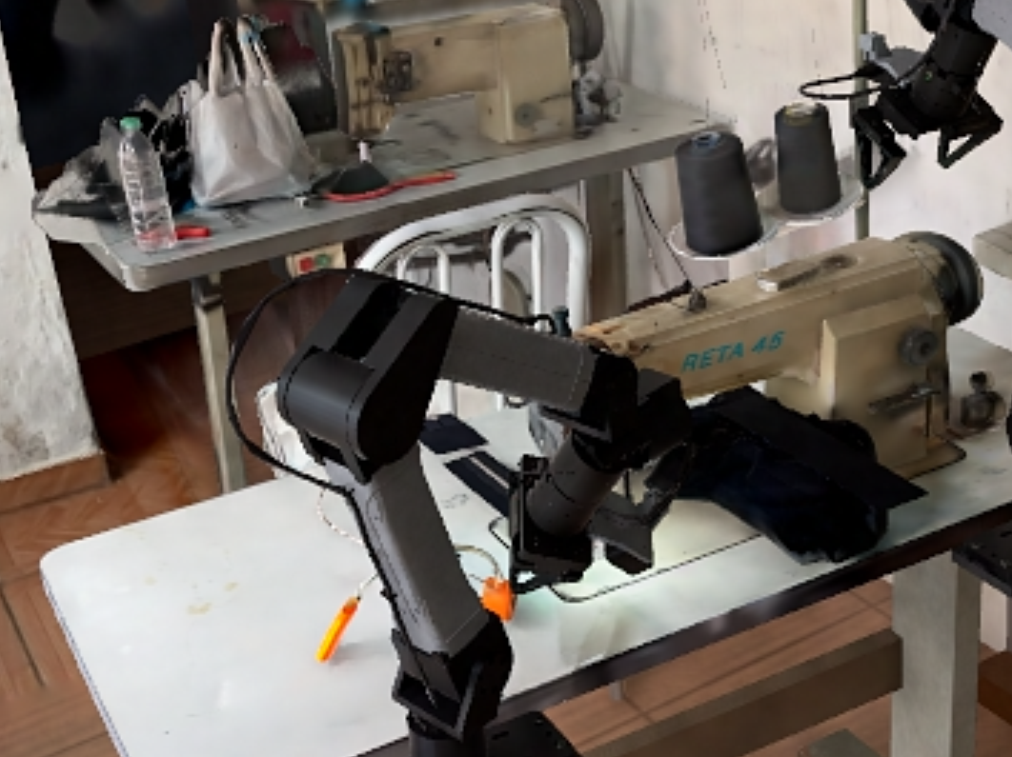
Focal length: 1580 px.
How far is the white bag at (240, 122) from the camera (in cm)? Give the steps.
Physical span ≈ 30.8 cm
Edge pixels: (217, 23), (259, 202)
Span in pixels = √((259 - 217)² + (202 - 23)²) = 184 px
Distance = focal length · physical span / span in pixels = 1580 · 30.8 / 184 = 264.5 cm
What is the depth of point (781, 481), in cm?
158.0
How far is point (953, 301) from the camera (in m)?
1.666
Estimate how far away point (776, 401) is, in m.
1.701
